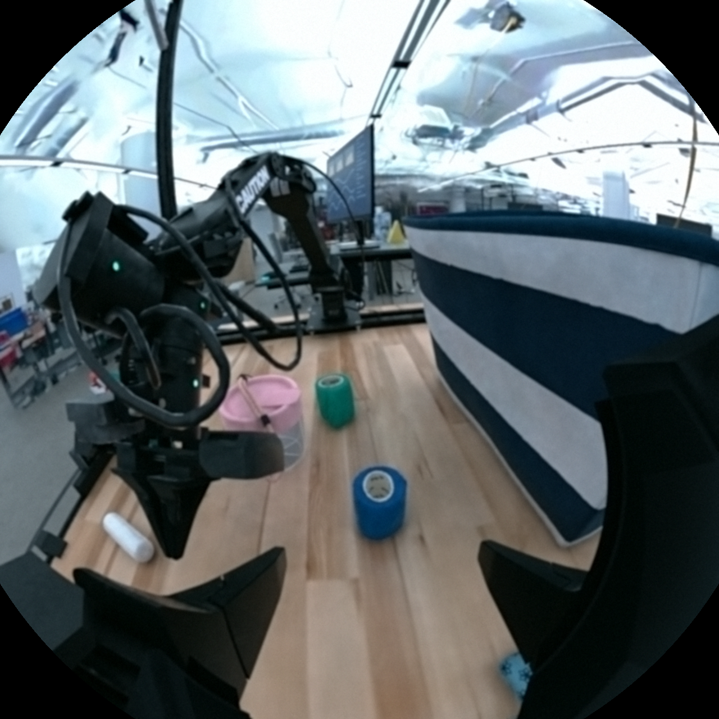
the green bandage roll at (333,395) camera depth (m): 0.36
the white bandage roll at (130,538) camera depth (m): 0.18
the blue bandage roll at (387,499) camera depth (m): 0.21
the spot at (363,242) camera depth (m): 1.21
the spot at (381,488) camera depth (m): 0.24
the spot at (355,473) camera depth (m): 0.30
